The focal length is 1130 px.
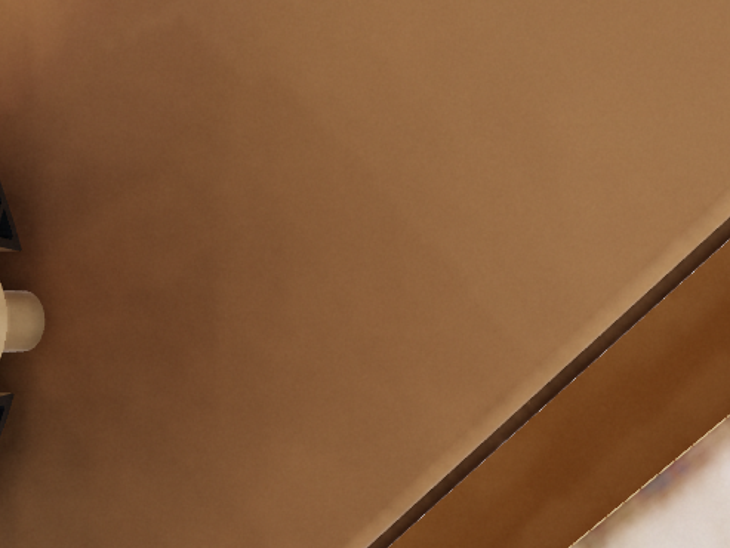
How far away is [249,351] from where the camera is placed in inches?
6.47

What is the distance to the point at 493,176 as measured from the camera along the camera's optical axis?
0.468 ft

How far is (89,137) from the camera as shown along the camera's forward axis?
0.605ft

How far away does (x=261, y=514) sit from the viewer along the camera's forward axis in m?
0.162

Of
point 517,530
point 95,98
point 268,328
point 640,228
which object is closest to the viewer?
point 640,228

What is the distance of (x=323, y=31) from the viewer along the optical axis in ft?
0.520

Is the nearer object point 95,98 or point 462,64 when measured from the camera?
point 462,64

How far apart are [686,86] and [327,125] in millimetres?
51

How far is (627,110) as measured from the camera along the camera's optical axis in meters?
0.133

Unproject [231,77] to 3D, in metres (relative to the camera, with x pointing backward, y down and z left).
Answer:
(-0.168, -0.029, 0.019)

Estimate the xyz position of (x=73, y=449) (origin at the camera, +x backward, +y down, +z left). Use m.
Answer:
(-0.184, 0.028, 0.046)

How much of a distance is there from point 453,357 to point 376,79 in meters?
0.039

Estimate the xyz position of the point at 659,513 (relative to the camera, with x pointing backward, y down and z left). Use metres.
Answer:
(-0.237, 0.051, -0.063)

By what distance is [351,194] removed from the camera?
155 mm

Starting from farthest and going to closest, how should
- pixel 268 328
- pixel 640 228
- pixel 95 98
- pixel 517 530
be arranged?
pixel 517 530, pixel 95 98, pixel 268 328, pixel 640 228

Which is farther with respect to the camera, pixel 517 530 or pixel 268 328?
pixel 517 530

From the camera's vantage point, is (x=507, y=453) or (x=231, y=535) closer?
(x=231, y=535)

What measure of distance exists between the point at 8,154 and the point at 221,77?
4.8cm

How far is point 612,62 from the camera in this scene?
0.439 ft

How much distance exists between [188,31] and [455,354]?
6.7cm

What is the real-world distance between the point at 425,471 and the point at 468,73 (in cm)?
5.2

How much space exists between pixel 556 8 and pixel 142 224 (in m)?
0.074

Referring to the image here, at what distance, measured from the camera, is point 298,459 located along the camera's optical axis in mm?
159
